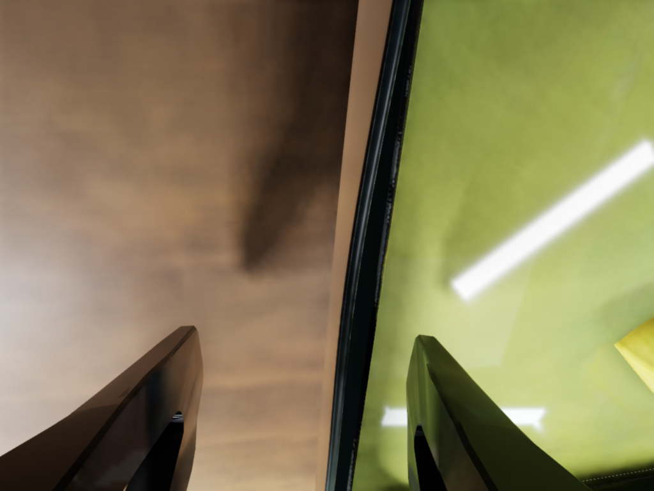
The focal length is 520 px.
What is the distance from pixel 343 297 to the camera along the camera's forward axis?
6.5 centimetres

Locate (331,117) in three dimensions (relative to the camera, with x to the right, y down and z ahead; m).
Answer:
(0.001, -0.024, 0.099)

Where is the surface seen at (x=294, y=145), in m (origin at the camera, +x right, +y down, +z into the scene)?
(-0.006, -0.019, 0.101)

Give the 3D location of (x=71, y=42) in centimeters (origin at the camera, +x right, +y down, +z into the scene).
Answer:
(-4.1, -3.3, 8.3)

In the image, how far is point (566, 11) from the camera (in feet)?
0.28

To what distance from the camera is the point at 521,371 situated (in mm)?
135

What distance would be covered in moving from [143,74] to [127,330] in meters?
0.06

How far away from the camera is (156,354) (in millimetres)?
83

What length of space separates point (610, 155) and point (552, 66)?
0.03m

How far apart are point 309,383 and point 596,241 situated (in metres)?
0.08

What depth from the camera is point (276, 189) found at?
105 mm

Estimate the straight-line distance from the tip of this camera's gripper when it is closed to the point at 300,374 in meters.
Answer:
0.04

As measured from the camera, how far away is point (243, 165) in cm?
10.1

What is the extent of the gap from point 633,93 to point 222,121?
77 mm

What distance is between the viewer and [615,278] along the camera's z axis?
0.405 ft

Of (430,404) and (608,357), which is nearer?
(430,404)

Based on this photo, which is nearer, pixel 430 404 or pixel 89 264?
pixel 430 404

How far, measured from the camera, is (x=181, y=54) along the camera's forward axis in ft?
0.29

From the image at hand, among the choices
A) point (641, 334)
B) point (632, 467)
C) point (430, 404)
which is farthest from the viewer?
point (632, 467)

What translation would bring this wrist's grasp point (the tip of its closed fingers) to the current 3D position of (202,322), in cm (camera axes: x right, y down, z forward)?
(-2.5, -0.5, 2.0)

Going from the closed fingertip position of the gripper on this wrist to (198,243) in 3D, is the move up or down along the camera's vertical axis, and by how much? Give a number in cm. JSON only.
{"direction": "up", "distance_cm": 2.3}

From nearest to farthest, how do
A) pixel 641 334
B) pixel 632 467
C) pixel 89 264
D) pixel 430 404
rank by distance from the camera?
pixel 430 404 < pixel 89 264 < pixel 641 334 < pixel 632 467

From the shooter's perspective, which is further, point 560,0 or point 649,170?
point 649,170

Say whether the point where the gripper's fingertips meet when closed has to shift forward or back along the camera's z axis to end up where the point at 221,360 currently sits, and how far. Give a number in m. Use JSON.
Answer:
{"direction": "forward", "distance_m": 0.028}

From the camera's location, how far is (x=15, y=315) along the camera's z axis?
10.8 cm

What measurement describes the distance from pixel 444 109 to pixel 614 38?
0.03 metres

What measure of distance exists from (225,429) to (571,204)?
103 millimetres
